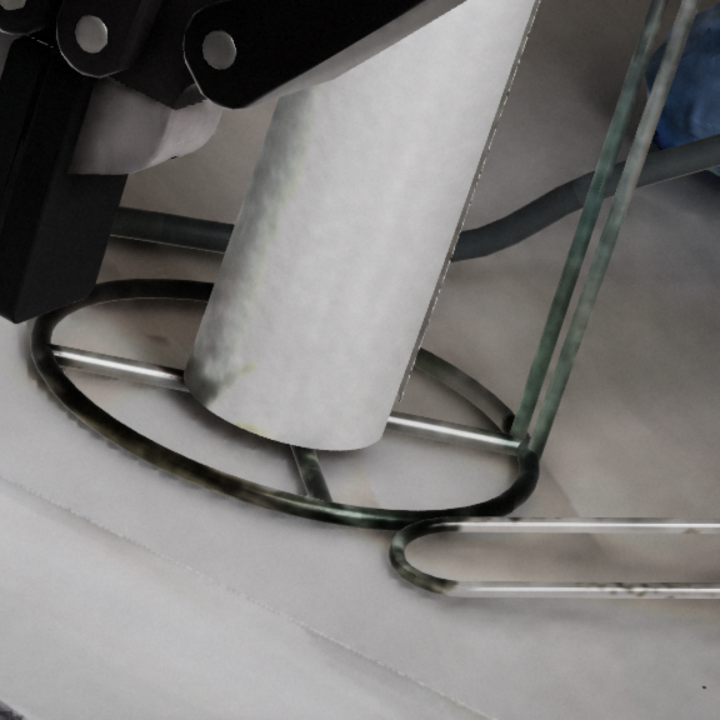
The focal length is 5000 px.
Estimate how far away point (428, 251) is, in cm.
115.0
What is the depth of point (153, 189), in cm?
130.8
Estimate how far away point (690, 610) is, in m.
1.147
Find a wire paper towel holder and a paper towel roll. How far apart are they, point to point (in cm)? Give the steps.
Wire paper towel holder: at (520, 421), depth ≈ 119.9 cm
Paper towel roll: at (356, 203), depth ≈ 113.8 cm
Difference across the image ≈ 6.6 cm
Depth difference = 119.9 − 113.8 = 6.1 cm
Straight-line distance = √(difference across the image² + depth difference²) = √(6.6² + 6.1²) = 9.0 cm
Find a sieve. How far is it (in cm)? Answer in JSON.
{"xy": [609, 524], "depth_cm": 114.1}
